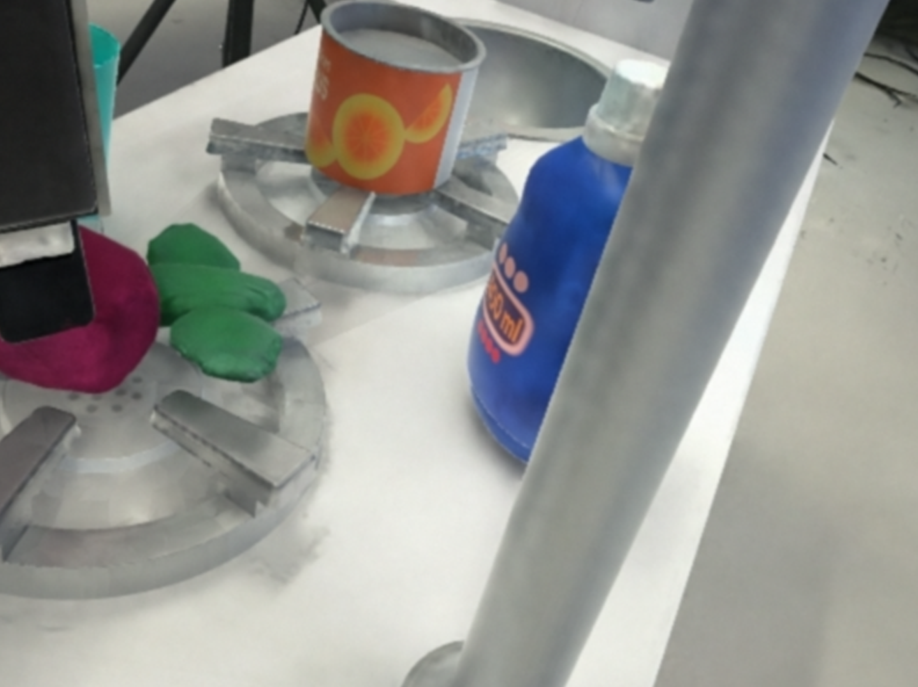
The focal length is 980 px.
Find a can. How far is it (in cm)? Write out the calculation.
Pixel: (356, 143)
Opposite edges: (311, 101), (460, 138)
Size in the image = sqrt((460 - 311)^2 + (138 - 101)^2) = 154 px
Physical size: about 6.1 cm
Depth = focal length * physical size / size in the image = 980 * 6.1 / 154 = 38.8 cm
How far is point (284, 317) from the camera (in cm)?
31.4
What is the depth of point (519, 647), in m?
0.204
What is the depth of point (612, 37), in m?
0.672
